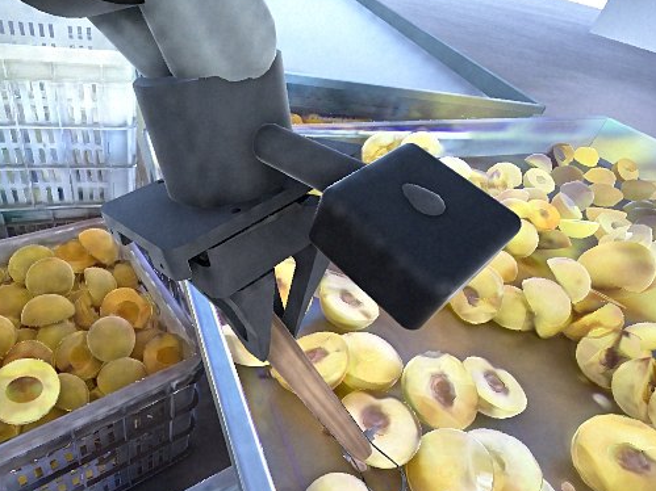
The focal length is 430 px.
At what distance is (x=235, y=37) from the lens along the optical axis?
0.128 m

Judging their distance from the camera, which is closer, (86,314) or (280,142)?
(280,142)

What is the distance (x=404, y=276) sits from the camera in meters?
0.108

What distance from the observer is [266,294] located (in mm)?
174

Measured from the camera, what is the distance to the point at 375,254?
111mm

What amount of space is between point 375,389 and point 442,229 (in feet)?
1.022

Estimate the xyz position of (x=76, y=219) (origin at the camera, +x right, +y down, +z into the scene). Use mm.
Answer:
(-474, -48, 741)

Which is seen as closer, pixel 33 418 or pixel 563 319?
pixel 33 418

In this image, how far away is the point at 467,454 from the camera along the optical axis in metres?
0.346

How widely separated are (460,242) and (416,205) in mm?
15

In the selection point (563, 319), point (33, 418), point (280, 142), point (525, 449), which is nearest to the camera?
point (280, 142)

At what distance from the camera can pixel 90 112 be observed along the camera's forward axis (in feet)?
2.054

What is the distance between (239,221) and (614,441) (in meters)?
0.415

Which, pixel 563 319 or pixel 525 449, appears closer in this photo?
pixel 525 449

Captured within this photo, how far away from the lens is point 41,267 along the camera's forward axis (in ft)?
1.841

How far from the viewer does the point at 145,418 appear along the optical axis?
1.772 ft

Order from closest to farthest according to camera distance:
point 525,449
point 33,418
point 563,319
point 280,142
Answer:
point 280,142 < point 525,449 < point 33,418 < point 563,319

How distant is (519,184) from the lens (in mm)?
894

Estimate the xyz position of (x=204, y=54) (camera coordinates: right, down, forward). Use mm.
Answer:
(-38, -58, 127)

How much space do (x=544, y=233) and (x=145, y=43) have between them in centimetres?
66.6

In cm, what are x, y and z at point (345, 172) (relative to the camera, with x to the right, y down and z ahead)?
(0.4, -2.1, 12.9)

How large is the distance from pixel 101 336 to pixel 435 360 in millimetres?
401

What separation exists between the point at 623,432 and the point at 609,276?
24.8 cm
